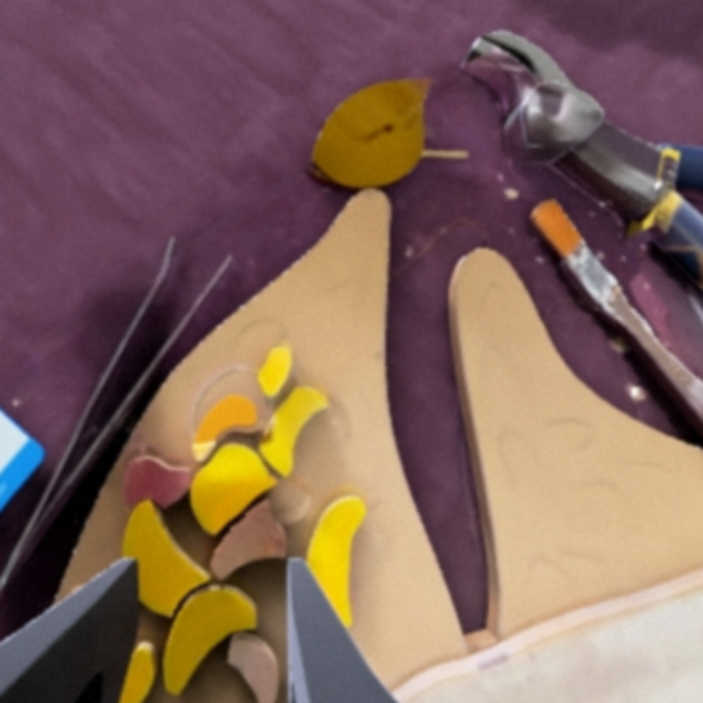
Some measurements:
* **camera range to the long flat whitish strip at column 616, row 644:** 14.3 cm
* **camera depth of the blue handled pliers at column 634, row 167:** 16.9 cm
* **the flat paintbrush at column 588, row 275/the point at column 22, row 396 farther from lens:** the flat paintbrush at column 588, row 275
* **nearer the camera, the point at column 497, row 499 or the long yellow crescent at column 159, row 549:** the long yellow crescent at column 159, row 549
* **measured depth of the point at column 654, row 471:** 15.8 cm
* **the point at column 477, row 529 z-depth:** 15.0 cm
